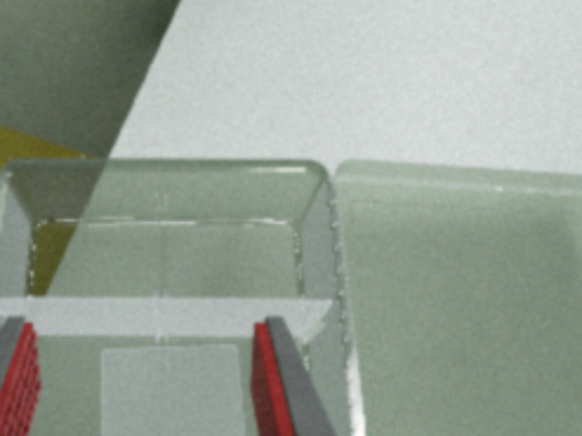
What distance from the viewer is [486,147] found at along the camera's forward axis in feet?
1.042

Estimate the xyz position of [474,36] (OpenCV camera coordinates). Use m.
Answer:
(0.085, -0.087, 0.343)

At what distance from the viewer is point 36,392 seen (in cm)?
16.6

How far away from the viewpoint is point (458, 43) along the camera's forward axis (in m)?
0.340

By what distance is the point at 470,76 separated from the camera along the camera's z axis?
0.333m

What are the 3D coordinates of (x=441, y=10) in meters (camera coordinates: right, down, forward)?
(0.071, -0.101, 0.347)

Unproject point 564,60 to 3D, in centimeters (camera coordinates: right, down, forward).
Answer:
(12.5, -7.4, 34.4)

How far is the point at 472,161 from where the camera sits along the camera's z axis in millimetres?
314

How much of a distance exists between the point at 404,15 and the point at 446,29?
0.021 meters

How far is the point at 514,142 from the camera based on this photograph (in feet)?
1.053

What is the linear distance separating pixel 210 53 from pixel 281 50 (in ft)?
0.110

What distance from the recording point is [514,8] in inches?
13.92

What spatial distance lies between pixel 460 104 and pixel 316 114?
0.066 m

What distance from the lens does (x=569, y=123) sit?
1.081 feet

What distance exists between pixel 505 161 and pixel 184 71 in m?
0.147

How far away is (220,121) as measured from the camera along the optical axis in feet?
0.991
